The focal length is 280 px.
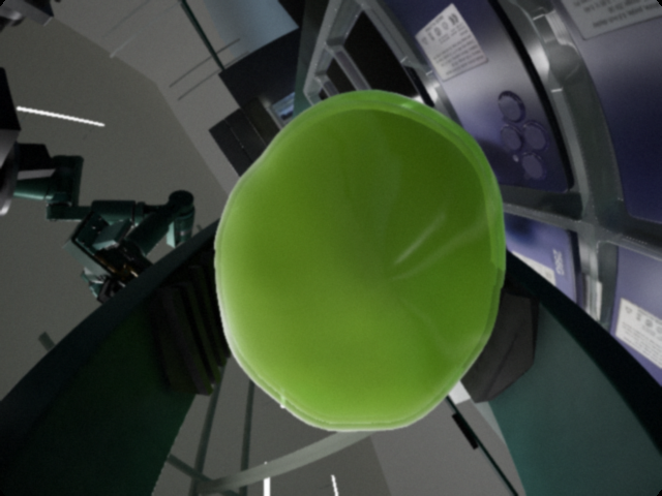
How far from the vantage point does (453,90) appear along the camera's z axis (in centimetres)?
15.6

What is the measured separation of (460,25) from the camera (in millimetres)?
108

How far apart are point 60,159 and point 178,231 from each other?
0.376m

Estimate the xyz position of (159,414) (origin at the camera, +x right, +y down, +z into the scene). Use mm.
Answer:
(-26, 26, 32)

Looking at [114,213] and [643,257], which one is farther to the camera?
[114,213]

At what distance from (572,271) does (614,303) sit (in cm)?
3.8

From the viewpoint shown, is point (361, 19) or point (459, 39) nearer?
point (459, 39)

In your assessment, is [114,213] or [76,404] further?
[114,213]

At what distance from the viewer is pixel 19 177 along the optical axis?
291 mm

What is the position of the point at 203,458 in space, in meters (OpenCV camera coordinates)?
(-0.648, 1.068, 1.050)

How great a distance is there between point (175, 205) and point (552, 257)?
0.663 meters

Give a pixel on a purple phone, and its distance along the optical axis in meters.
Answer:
[468,63], 0.126 meters

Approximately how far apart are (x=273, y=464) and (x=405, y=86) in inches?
46.32

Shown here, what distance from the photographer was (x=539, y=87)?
9.6 centimetres

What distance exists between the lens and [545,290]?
0.034 m

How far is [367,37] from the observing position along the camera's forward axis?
0.195 m

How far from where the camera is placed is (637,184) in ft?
0.220

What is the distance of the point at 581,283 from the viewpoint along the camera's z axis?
0.464 ft
